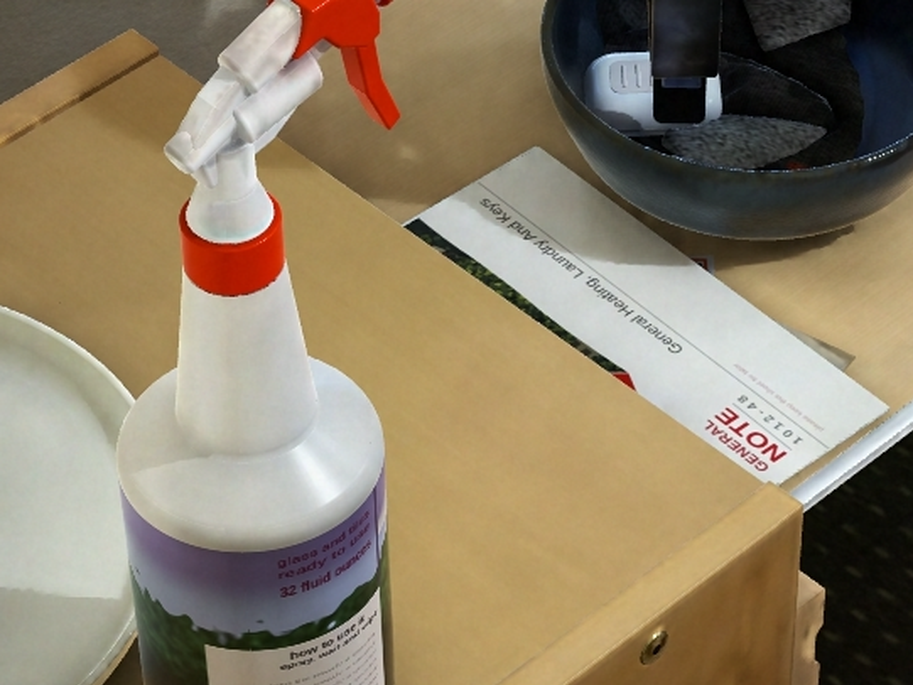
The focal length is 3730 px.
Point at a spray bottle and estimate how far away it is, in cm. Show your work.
Pixel: (255, 542)
Edges: (126, 543), (388, 530)
Size in pixels = sqrt((388 - 126)**2 + (543 - 530)**2) = 262 px
True size ~ 8.7 cm
Depth = focal length * true size / size in pixels = 3730 * 8.7 / 262 = 123.9 cm
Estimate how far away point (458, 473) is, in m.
1.422
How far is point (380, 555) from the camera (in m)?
1.253
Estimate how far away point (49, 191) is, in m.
1.531
